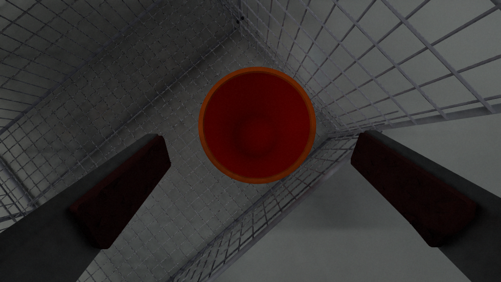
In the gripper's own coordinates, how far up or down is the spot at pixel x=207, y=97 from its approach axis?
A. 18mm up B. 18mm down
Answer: A
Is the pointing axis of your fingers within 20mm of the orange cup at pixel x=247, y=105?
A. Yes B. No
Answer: A
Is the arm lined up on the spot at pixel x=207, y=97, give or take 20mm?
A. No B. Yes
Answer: A
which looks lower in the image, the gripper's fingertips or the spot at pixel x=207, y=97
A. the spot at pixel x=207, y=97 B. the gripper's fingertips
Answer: B
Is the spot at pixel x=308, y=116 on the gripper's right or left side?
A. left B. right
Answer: B
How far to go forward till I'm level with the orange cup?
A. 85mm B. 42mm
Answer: A
